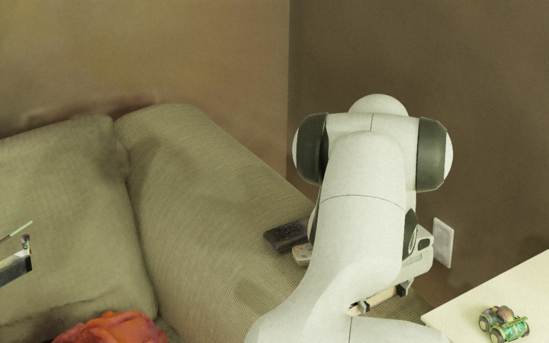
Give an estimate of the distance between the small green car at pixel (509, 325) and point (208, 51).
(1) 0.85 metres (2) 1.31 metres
2

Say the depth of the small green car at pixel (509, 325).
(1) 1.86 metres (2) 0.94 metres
1

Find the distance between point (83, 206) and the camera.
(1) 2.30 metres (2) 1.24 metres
1

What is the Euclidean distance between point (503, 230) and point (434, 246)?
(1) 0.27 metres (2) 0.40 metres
1

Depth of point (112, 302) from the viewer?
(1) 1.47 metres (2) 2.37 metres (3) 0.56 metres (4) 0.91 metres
2

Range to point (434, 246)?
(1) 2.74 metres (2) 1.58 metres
1

